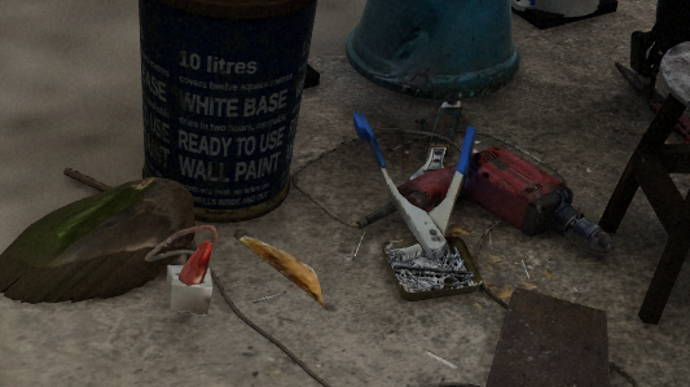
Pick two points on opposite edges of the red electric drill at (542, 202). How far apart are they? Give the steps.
True span ≈ 8.6 cm
Edges: (528, 236), (554, 177)
Span in the image = sqrt((554 - 528)^2 + (236 - 177)^2) = 64 px
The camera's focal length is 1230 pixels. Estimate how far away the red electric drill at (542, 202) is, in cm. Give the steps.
Depth = focal length * true span / span in the image = 1230 * 8.6 / 64 = 165.3 cm
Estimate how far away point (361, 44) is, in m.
1.929
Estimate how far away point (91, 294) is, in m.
1.435
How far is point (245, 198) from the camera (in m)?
1.574
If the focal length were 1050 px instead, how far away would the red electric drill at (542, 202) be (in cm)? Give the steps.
Depth = focal length * true span / span in the image = 1050 * 8.6 / 64 = 141.1 cm
